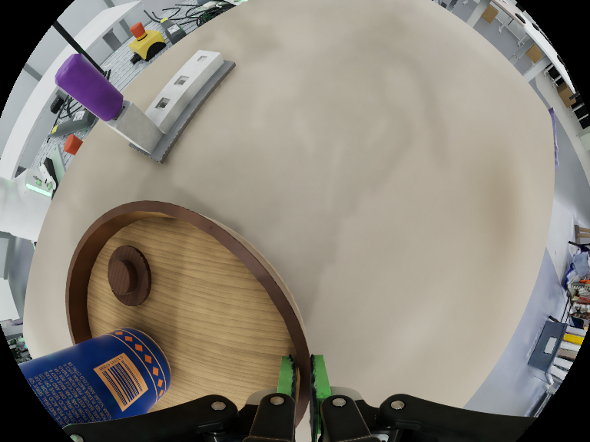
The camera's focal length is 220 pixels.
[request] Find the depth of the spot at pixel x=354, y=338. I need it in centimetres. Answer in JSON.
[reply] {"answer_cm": 15.0}
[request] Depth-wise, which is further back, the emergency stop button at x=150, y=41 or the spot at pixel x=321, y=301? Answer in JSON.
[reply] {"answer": "emergency stop button at x=150, y=41"}
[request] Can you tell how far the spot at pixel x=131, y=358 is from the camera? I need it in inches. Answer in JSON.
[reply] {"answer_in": 2.8}
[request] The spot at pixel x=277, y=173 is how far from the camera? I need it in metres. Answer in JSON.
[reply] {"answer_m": 0.167}
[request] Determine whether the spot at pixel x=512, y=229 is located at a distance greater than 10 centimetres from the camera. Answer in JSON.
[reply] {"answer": true}
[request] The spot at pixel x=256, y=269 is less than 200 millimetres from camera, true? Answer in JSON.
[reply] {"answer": true}
